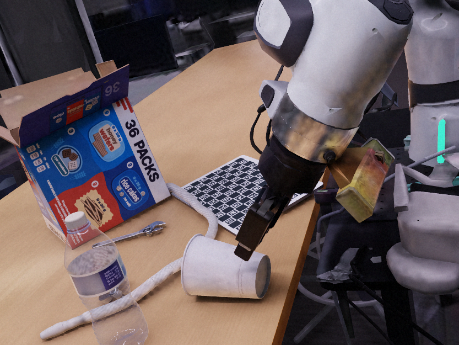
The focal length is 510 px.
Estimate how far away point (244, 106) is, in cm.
165.9
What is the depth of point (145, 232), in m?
0.96
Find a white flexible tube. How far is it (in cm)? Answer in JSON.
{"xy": [188, 196], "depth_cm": 103.7}
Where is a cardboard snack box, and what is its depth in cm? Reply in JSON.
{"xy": [63, 114], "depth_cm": 90.9}
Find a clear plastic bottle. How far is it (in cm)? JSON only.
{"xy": [111, 294], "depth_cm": 62.3}
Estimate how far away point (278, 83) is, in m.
0.59
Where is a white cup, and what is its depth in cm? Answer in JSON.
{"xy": [215, 265], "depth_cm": 69.2}
